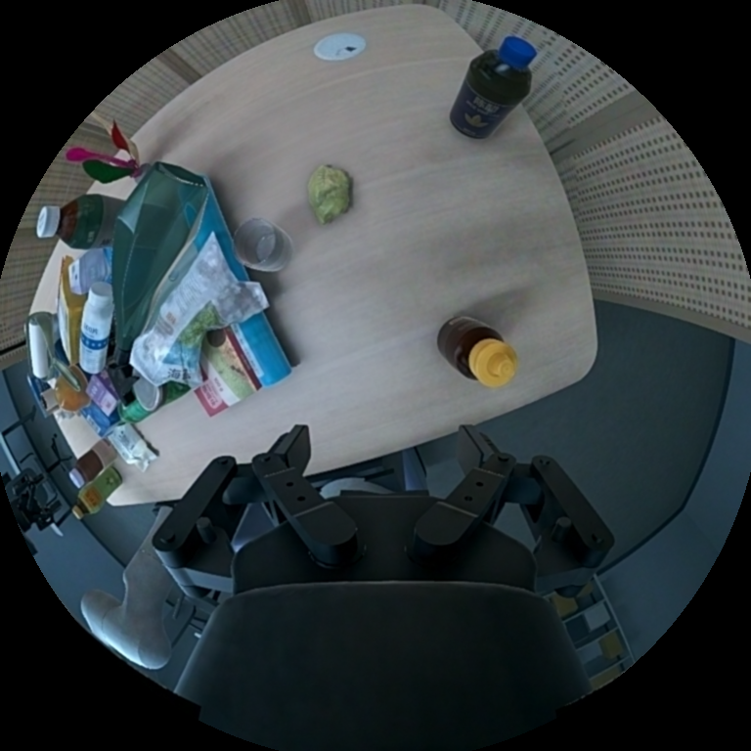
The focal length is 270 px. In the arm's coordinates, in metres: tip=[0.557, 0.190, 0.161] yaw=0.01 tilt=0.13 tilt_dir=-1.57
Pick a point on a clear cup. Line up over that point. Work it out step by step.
Clear cup: pixel (253, 239)
Going straight down, the gripper lands at: (382, 353)
Gap right in the image ≈ -0.145 m
Gap up in the image ≈ 0.144 m
Image right, in the arm's axes = (cos(yaw), sin(yaw)) = (cos(0.01), sin(0.01)) = (1.000, 0.010)
Image up, in the arm's axes = (-sin(yaw), cos(yaw)) = (-0.010, 1.000)
Move = gap right × image right + gap up × image up = -0.145 × (1.000, 0.010) + 0.144 × (-0.010, 1.000) = (-0.146, 0.143) m
Goal = tip + move = (0.557, 0.190) + (-0.146, 0.143) = (0.411, 0.333) m
Distance to move = √((-0.146)² + 0.143²) = 0.204 m
Lined up already (within 0.02 m)? 0.204 ≥ 0.02, so no
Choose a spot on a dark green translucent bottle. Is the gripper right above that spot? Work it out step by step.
Dark green translucent bottle: pixel (147, 253)
Going straight down, the gripper lands at: (382, 353)
Gap right in the image ≈ -0.229 m
Gap up in the image ≈ 0.140 m
Image right, in the arm's axes = (cos(yaw), sin(yaw)) = (cos(0.01), sin(0.01)) = (1.000, 0.010)
Image up, in the arm's axes = (-sin(yaw), cos(yaw)) = (-0.010, 1.000)
Move = gap right × image right + gap up × image up = -0.229 × (1.000, 0.010) + 0.140 × (-0.010, 1.000) = (-0.230, 0.138) m
Goal = tip + move = (0.557, 0.190) + (-0.230, 0.138) = (0.327, 0.328) m
Distance to move = √((-0.230)² + 0.138²) = 0.268 m
Lined up (within 0.02 m)? 0.268 ≥ 0.02, so no
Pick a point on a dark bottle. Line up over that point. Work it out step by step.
Dark bottle: pixel (455, 348)
Going straight down, the gripper lands at: (382, 353)
Gap right in the image ≈ 0.069 m
Gap up in the image ≈ 0.024 m
Image right, in the arm's axes = (cos(yaw), sin(yaw)) = (cos(0.01), sin(0.01)) = (1.000, 0.010)
Image up, in the arm's axes = (-sin(yaw), cos(yaw)) = (-0.010, 1.000)
Move = gap right × image right + gap up × image up = 0.069 × (1.000, 0.010) + 0.024 × (-0.010, 1.000) = (0.069, 0.025) m
Goal = tip + move = (0.557, 0.190) + (0.069, 0.025) = (0.626, 0.215) m
Distance to move = √(0.069² + 0.025²) = 0.073 m
Lined up already (within 0.02 m)? 0.073 ≥ 0.02, so no
